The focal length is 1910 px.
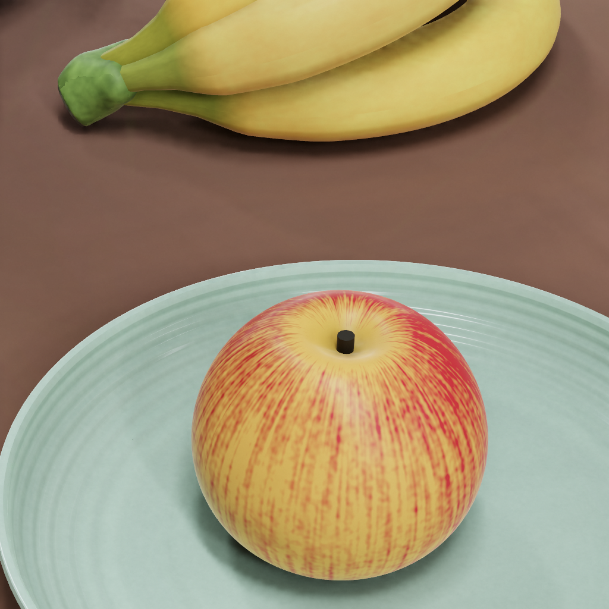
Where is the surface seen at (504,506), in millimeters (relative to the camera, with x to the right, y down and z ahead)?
(53, 54, 505)

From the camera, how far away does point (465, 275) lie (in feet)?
1.832

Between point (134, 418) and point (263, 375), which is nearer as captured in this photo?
point (263, 375)

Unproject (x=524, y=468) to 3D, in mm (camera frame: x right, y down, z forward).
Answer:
(60, 45, 518)

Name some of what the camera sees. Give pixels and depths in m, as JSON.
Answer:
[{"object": "apple", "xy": [333, 418], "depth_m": 0.443}]

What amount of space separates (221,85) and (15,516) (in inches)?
7.81

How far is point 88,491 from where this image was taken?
19.67 inches

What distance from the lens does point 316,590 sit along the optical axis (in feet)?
1.563

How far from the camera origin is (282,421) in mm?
446

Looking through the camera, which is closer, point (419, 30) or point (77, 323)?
point (77, 323)

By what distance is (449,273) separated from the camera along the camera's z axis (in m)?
0.559

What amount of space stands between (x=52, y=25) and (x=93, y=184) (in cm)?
11.4

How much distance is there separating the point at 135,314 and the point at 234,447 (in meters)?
0.092

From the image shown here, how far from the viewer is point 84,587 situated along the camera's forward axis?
0.471 metres

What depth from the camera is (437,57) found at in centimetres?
64.9

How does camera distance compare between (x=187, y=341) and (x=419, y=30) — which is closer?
(x=187, y=341)

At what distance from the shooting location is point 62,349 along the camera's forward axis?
1.836ft

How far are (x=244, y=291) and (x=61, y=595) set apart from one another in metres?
0.123
